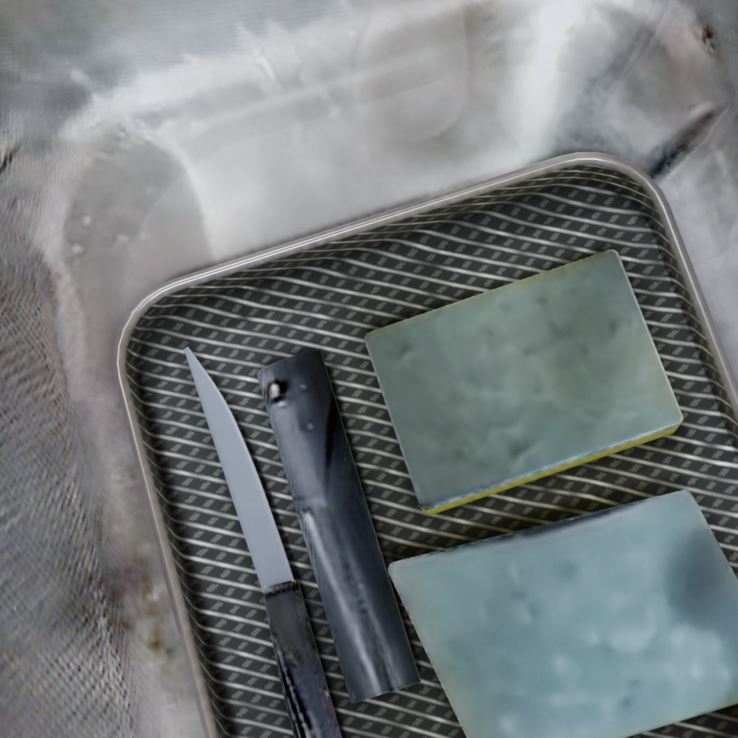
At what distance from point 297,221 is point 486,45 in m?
0.109

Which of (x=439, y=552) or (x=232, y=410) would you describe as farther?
(x=232, y=410)

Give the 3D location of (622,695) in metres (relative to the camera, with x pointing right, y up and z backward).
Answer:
(0.090, -0.116, -0.451)

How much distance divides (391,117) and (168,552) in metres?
0.204

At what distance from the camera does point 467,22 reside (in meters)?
0.532

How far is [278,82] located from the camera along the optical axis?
536 mm

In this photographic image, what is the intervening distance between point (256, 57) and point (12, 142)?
0.361ft

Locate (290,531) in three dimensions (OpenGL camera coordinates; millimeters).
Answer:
(-31, -64, -499)

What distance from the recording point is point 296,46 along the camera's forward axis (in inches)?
20.75

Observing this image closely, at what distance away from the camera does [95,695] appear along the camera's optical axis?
440mm

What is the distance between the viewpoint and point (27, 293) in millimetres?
496

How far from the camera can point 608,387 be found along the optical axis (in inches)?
18.83

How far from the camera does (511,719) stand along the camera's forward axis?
0.453m

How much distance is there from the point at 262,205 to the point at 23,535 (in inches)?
7.11

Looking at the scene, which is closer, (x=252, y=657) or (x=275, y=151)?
(x=252, y=657)

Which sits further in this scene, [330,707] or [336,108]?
[336,108]

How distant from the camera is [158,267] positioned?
1.744 feet
